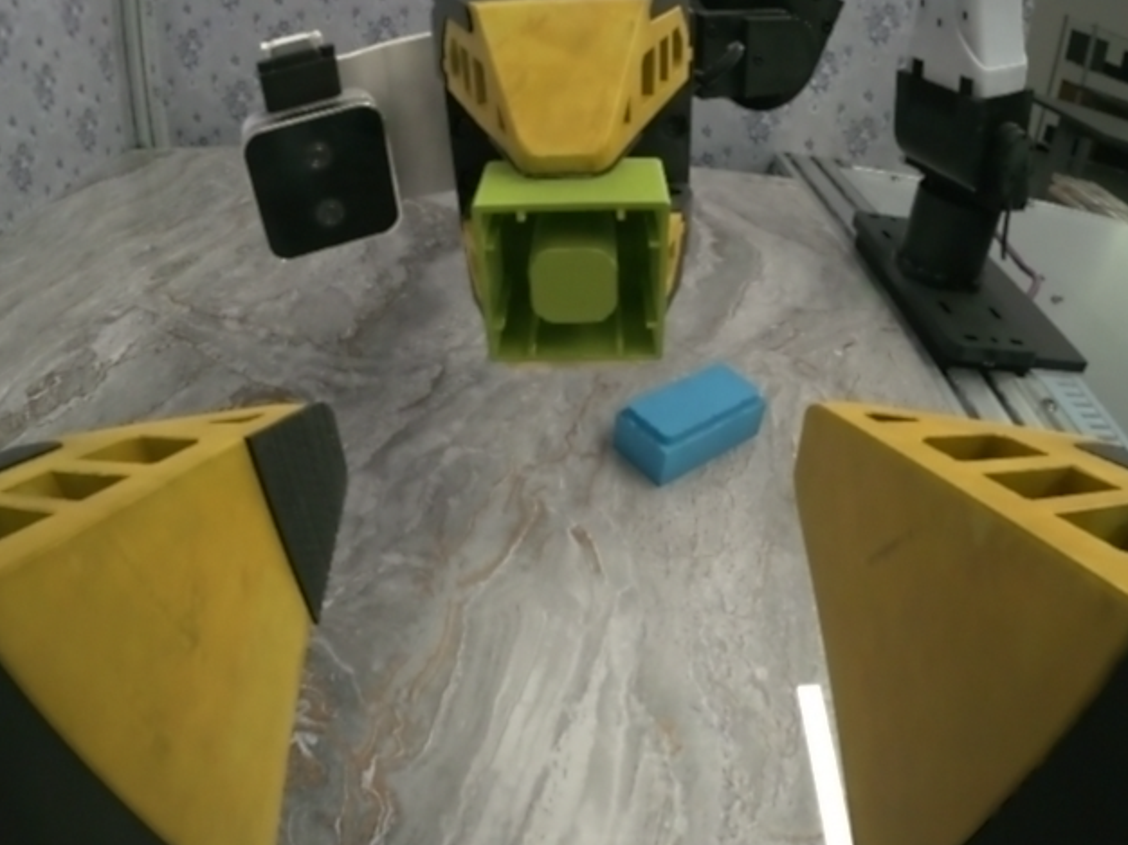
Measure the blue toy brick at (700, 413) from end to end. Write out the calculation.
Physical span ≈ 6.7 cm
Endpoints: (623, 456), (754, 385)
Span in the image = √((754 − 623)² + (456 − 385)²) = 149 px
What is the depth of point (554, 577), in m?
0.243
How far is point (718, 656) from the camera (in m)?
0.219
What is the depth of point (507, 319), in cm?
13.7
